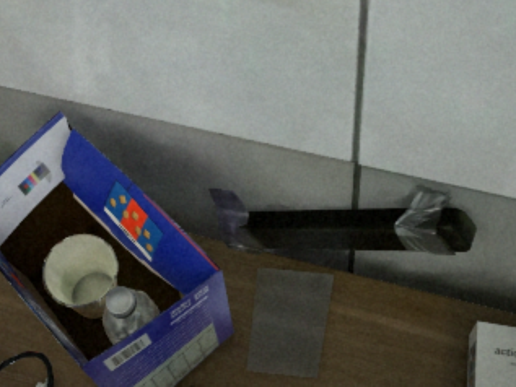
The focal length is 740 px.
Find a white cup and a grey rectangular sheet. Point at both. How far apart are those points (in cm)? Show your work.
White cup: pixel (91, 277), depth ≈ 97.2 cm
Grey rectangular sheet: pixel (288, 296), depth ≈ 92.4 cm
Offset across the image ≈ 25.1 cm
Depth offset = 97.2 − 92.4 = 4.8 cm
Straight-line distance = √(offset across the image² + depth offset²) = √(25.1² + 4.8²) = 25.6 cm
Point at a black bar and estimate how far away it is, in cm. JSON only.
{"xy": [254, 236], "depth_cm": 93.1}
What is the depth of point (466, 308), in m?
0.882
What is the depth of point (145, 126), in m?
0.846
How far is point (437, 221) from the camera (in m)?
0.748
